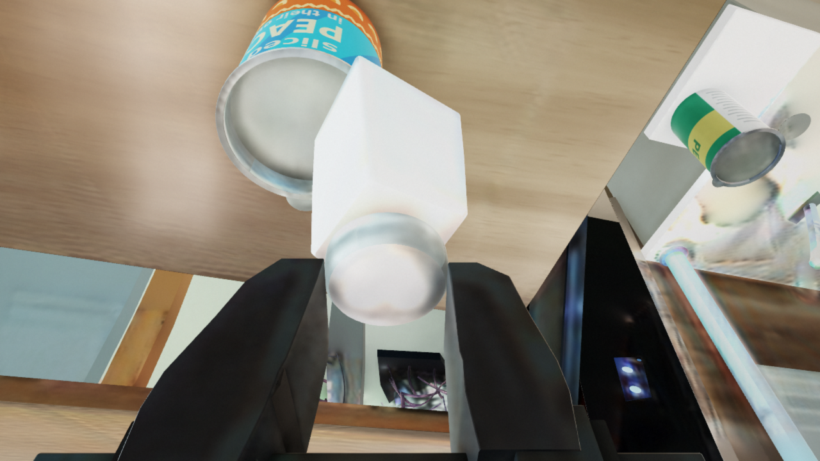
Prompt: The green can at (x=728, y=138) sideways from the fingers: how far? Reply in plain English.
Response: 27.6cm right.

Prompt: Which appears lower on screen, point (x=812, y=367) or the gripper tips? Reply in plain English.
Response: Point (x=812, y=367) is lower in the image.

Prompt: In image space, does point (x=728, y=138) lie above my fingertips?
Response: Yes.

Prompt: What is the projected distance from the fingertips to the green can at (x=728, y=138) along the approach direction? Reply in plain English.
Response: Something like 30.2cm.

